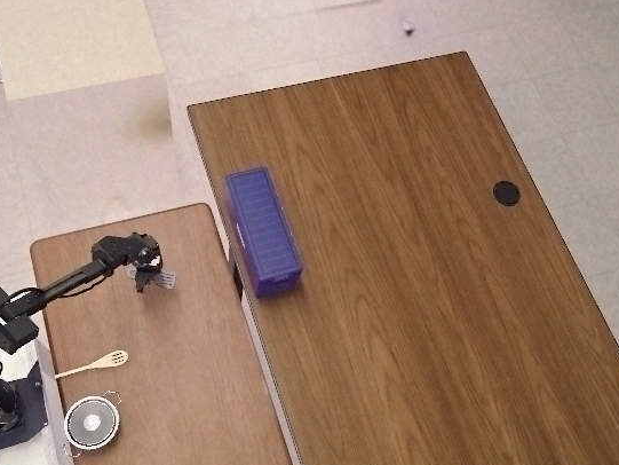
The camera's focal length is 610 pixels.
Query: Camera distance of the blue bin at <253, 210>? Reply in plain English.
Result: Approximately 1.21 m.
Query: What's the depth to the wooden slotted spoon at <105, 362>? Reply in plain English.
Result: Maybe 1.26 m.
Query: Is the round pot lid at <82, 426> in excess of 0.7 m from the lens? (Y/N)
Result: Y
